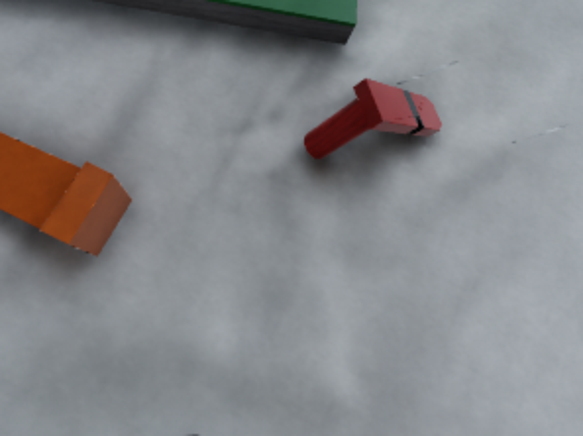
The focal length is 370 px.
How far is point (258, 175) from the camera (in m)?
0.157
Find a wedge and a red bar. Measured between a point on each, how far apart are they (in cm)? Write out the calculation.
Wedge: pixel (77, 203), depth ≈ 11.5 cm
Red bar: pixel (370, 101), depth ≈ 13.3 cm
Offset in the image plane ≈ 10.5 cm
Depth offset = 13.3 - 11.5 = 1.8 cm
Total distance = √(offset in the image plane² + depth offset²) = √(10.5² + 1.8²) = 10.7 cm
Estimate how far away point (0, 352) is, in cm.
12.9
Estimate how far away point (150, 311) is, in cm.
13.8
